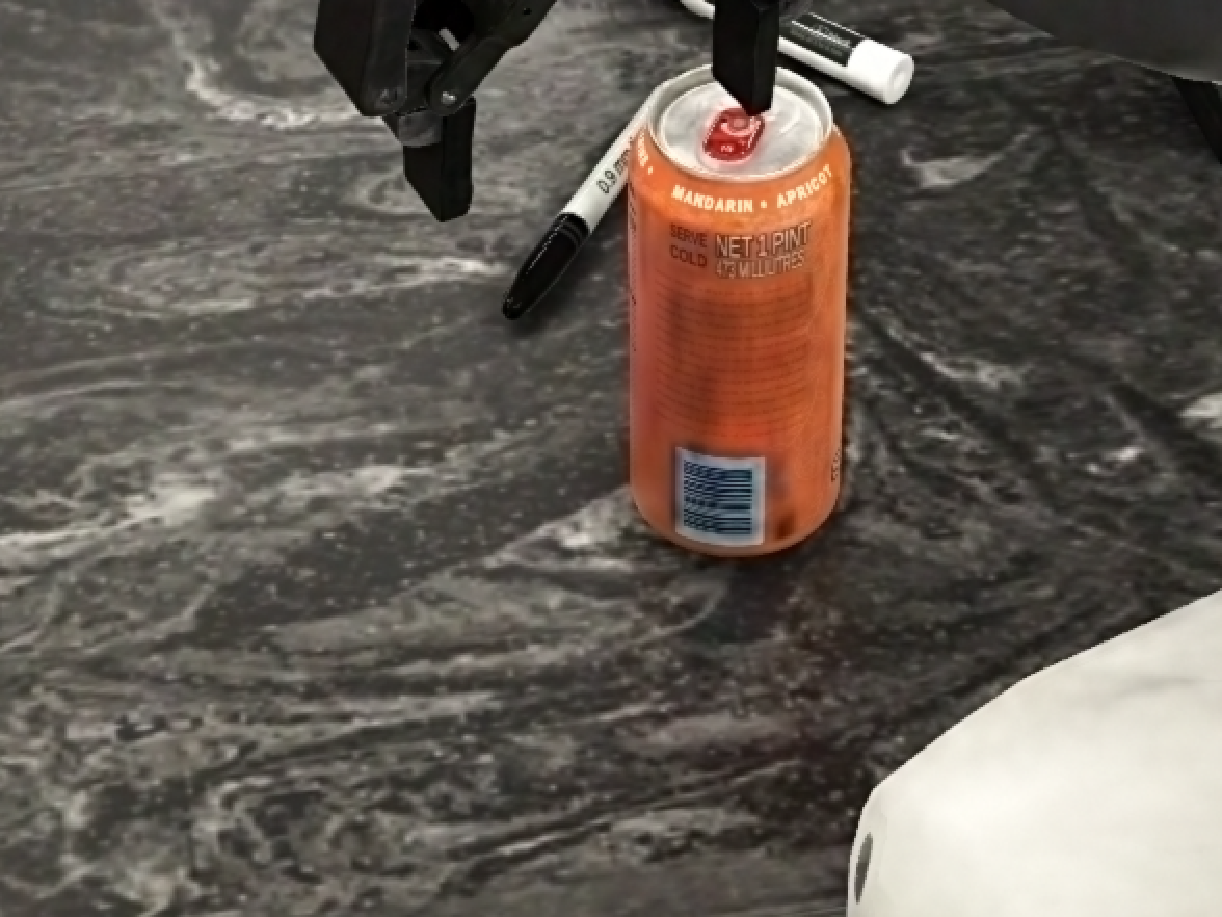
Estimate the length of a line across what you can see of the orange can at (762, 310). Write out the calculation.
True span ≈ 6.5 cm
Opposite edges: (629, 310), (845, 310)
Span in the image = 845 − 629 = 216 px
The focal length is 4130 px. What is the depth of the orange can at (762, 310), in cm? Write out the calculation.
Depth = focal length × true span / span in the image = 4130 × 6.5 / 216 = 124.3 cm
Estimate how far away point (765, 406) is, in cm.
125.6
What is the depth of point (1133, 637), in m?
0.981
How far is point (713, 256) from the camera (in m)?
1.215
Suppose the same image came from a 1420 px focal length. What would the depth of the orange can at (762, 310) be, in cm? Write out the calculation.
Depth = focal length × true span / span in the image = 1420 × 6.5 / 216 = 42.7 cm
